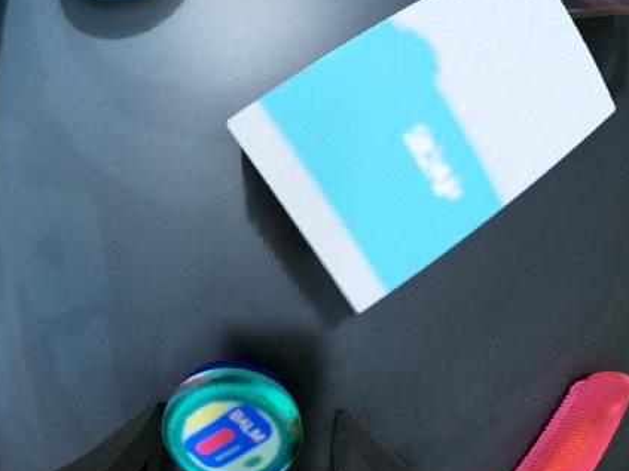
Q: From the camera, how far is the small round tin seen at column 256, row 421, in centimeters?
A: 9.5
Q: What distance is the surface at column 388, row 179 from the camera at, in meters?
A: 0.064
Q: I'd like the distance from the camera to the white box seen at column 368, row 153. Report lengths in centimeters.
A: 6.3
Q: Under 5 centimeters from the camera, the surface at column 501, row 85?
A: no
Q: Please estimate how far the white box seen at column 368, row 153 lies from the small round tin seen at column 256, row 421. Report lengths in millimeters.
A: 70
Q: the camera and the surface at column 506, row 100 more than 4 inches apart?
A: no
